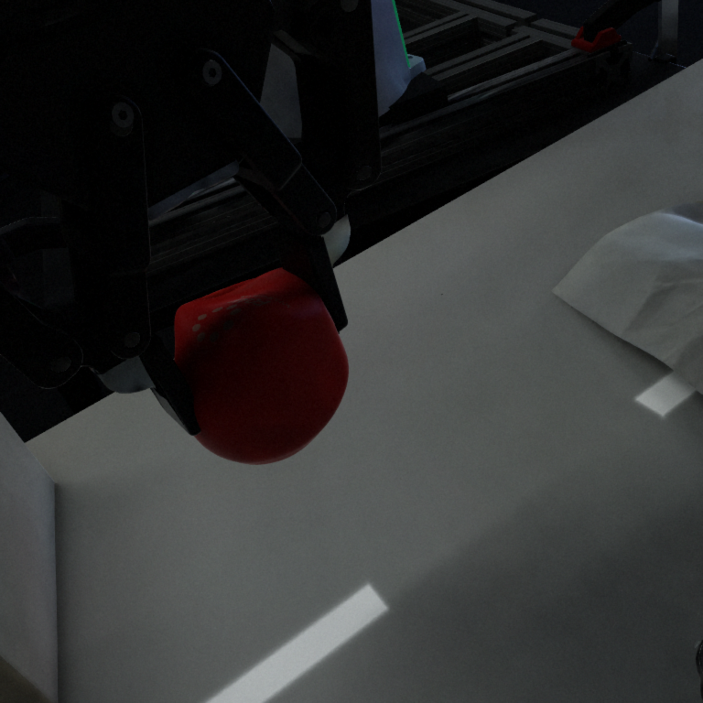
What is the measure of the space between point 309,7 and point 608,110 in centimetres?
51.0

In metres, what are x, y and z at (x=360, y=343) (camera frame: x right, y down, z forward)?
(0.005, -0.004, 0.409)

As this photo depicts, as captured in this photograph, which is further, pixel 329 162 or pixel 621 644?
pixel 621 644

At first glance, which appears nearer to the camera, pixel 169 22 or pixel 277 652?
pixel 169 22

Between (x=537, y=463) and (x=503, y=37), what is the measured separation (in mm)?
592

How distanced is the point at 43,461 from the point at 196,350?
0.23 meters

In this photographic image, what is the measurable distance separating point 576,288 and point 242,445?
9.11 inches

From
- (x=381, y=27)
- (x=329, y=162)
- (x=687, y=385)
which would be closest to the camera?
(x=329, y=162)

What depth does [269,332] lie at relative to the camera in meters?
0.21

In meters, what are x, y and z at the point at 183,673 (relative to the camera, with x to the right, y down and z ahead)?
(-0.064, 0.123, 0.280)

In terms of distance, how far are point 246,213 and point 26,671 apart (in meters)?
0.42

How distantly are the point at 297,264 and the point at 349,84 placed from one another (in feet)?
0.19

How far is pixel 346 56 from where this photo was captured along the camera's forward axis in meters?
0.20

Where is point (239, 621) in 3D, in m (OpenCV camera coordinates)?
(-0.045, 0.107, 0.292)

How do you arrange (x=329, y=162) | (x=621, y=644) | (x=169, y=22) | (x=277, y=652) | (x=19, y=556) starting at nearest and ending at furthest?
(x=169, y=22) → (x=329, y=162) → (x=621, y=644) → (x=277, y=652) → (x=19, y=556)

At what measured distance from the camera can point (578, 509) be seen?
11.50 inches

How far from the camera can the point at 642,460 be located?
0.991 feet

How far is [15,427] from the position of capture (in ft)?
6.30

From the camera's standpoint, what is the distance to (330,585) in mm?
294

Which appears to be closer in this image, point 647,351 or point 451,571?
point 451,571

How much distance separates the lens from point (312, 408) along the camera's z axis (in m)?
0.23

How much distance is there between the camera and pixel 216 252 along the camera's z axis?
611 millimetres

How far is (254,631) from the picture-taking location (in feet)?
0.94
